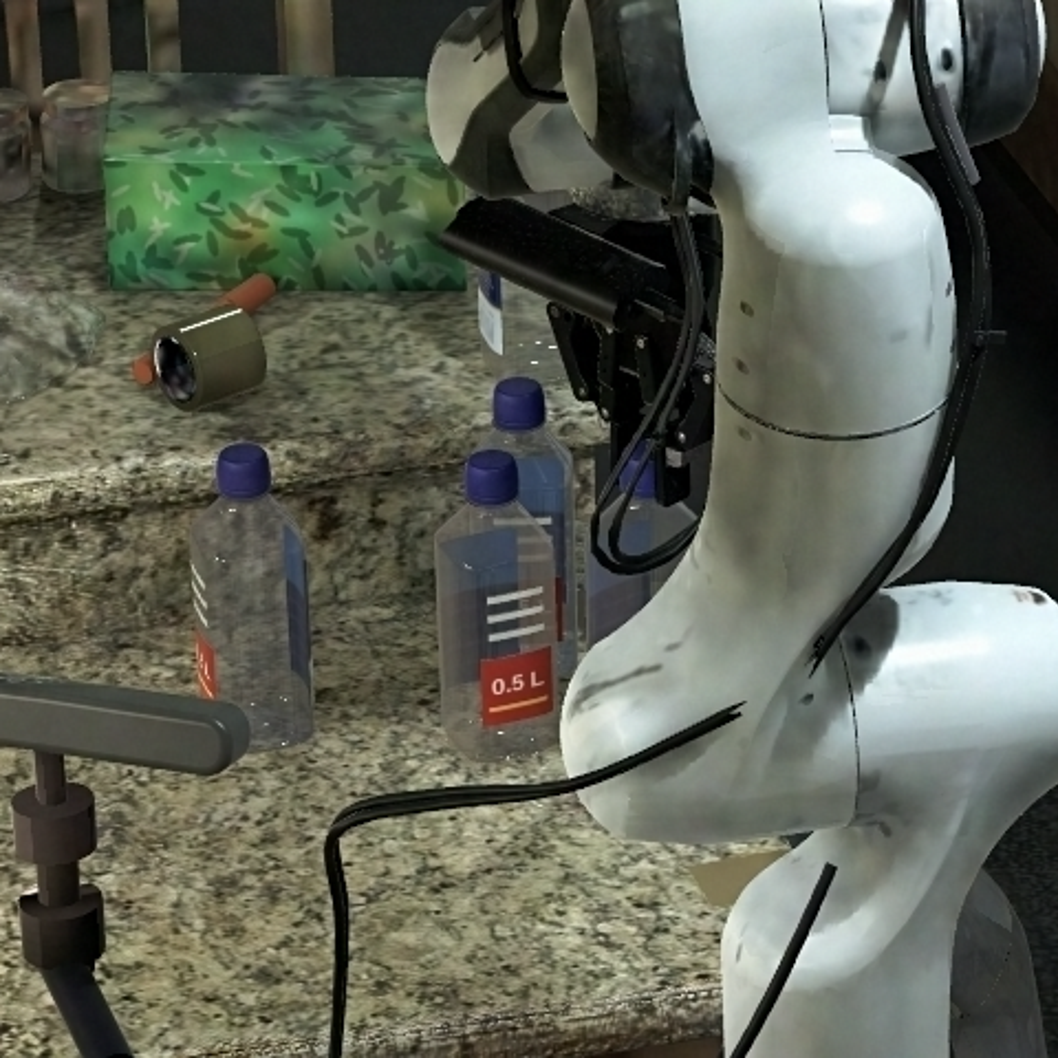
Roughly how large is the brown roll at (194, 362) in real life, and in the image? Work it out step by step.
Real span: about 7.2 cm
Edge pixels: (154, 376), (262, 339)
Span in pixels = sqrt((262 - 154)^2 + (376 - 339)^2) = 114 px
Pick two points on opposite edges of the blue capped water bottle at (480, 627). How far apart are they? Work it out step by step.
Real span: about 6.8 cm
Edge pixels: (439, 629), (555, 625)
Span in pixels = sqrt((555 - 439)^2 + (629 - 625)^2) = 116 px
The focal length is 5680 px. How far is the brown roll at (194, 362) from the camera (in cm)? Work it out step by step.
Distance from the camera = focal length * real span / span in pixels = 5680 * 7.2 / 114 = 358.7 cm
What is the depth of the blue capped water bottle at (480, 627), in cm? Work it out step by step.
Distance from the camera = focal length * real span / span in pixels = 5680 * 6.8 / 116 = 333.0 cm
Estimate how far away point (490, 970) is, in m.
3.07
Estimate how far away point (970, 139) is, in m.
2.58
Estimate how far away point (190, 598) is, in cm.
342.0
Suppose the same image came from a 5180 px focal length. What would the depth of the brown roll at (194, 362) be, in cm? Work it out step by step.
Distance from the camera = focal length * real span / span in pixels = 5180 * 7.2 / 114 = 327.2 cm
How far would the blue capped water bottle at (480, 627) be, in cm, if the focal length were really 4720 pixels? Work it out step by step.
Distance from the camera = focal length * real span / span in pixels = 4720 * 6.8 / 116 = 276.7 cm
